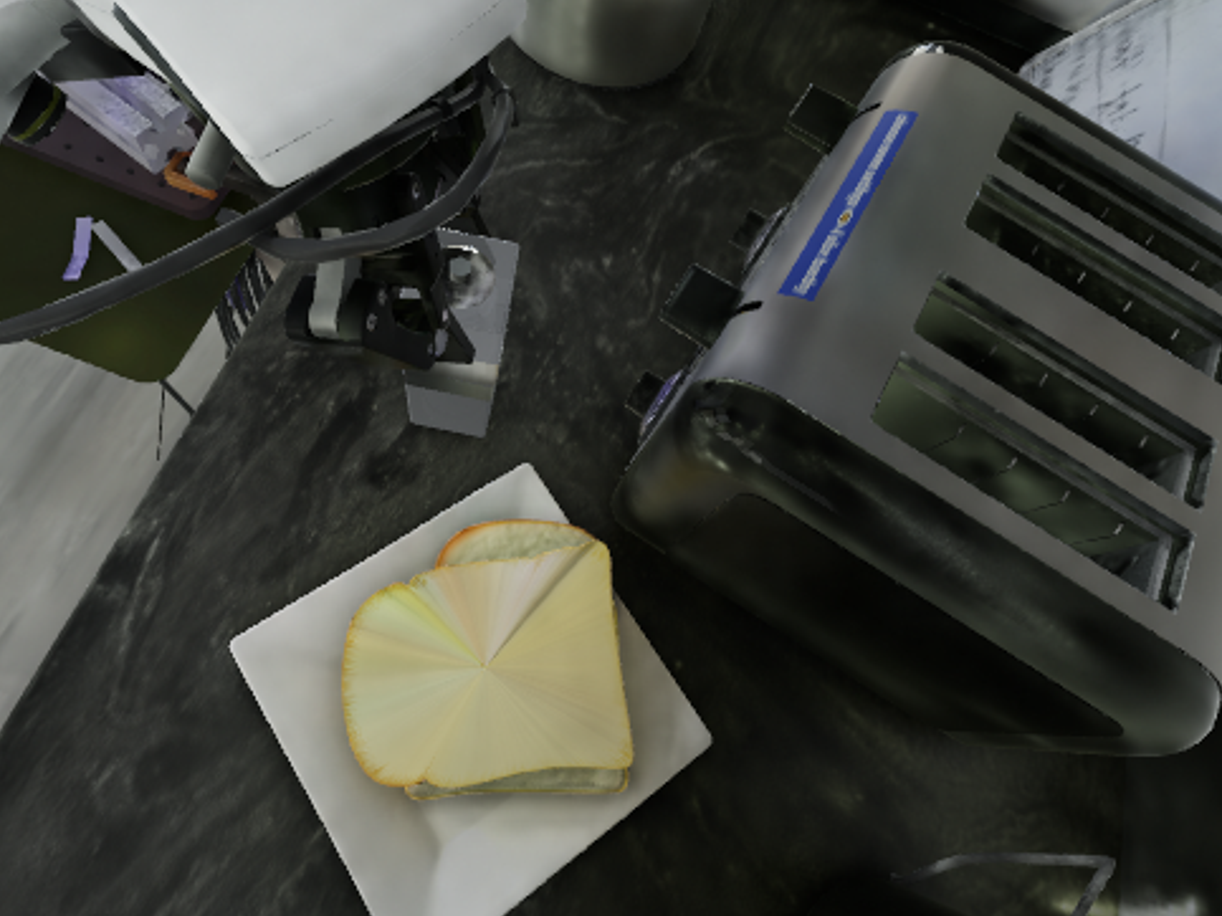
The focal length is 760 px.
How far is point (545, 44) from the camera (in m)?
0.548
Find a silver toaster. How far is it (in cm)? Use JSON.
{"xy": [1076, 365], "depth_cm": 33.0}
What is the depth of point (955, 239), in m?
0.336
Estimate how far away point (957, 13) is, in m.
0.660
